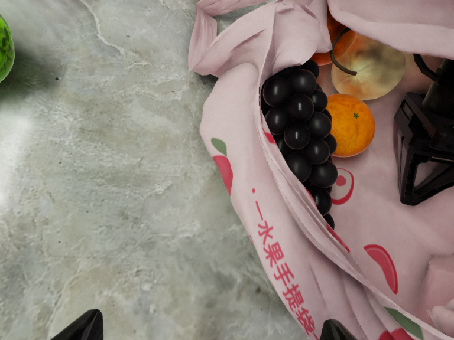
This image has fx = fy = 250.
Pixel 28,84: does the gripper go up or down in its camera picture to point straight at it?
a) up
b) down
a) up

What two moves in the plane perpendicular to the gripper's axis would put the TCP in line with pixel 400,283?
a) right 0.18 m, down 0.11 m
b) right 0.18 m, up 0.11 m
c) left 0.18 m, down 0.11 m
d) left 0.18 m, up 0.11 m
a) right 0.18 m, down 0.11 m

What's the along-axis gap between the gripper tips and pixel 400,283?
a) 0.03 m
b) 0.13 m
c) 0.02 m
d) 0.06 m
b) 0.13 m

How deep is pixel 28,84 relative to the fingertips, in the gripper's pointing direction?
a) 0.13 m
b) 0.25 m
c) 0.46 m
a) 0.13 m

